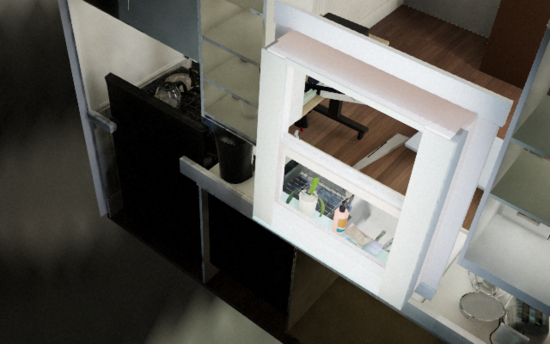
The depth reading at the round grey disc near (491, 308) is 2.99 metres.
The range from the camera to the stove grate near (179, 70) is 4.20 metres.
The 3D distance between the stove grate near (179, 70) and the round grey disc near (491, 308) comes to 2.39 metres.
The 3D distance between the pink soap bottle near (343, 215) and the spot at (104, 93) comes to 1.81 metres.
